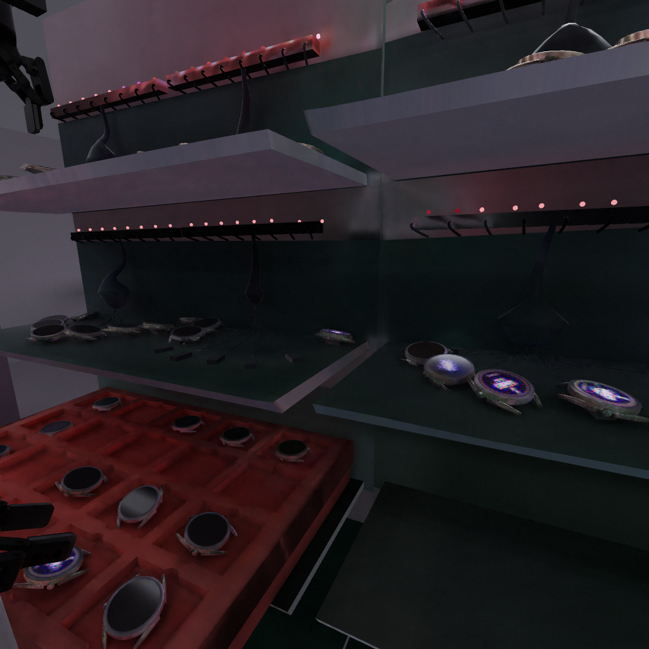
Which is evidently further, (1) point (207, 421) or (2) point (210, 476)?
(1) point (207, 421)

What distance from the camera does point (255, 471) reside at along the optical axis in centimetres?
51.5

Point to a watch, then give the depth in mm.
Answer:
(191, 335), 535 mm

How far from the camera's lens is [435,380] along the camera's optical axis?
0.349 meters

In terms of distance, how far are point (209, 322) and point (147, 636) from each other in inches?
15.69

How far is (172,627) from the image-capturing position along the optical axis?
308mm

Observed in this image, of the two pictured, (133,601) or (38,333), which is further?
(38,333)

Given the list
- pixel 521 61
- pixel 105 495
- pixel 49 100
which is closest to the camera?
pixel 521 61

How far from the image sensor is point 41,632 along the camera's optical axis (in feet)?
0.970

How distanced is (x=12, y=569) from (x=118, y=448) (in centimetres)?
30.5

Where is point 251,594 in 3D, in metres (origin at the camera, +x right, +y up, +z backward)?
(-0.067, -0.247, -0.342)

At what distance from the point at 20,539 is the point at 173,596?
13.5cm

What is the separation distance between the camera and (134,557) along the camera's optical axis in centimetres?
36.4

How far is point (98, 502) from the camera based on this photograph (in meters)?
0.443

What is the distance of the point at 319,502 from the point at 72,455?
0.375m

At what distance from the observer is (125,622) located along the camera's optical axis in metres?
0.300

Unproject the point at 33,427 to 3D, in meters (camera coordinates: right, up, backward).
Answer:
(-0.509, -0.180, -0.653)

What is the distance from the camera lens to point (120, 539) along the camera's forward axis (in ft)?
1.271
